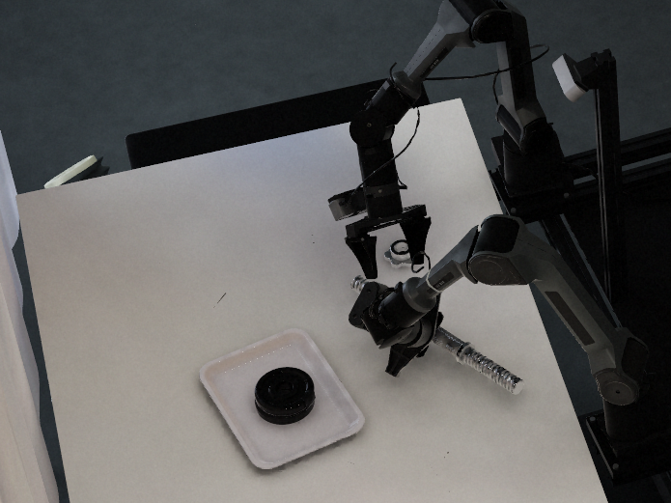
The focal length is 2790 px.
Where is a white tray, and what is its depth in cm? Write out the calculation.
Location: (273, 442)
Opposite edges: (231, 429), (330, 367)
Apparent size = sqrt((330 - 231)**2 + (429 - 367)**2) = 117 px
True size ~ 19.5 cm
Distance from the camera = focal length * true size / apparent size = 2790 * 19.5 / 117 = 465.0 cm
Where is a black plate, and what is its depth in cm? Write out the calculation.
Location: (264, 396)
Opposite edges: (254, 391), (314, 391)
Apparent size = 314 - 254 = 60 px
True size ~ 9.5 cm
Distance from the camera = focal length * true size / apparent size = 2790 * 9.5 / 60 = 441.8 cm
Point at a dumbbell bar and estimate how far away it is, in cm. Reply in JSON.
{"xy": [487, 366], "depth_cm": 436.4}
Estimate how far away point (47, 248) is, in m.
4.742
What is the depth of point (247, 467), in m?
4.343
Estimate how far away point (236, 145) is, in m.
5.483
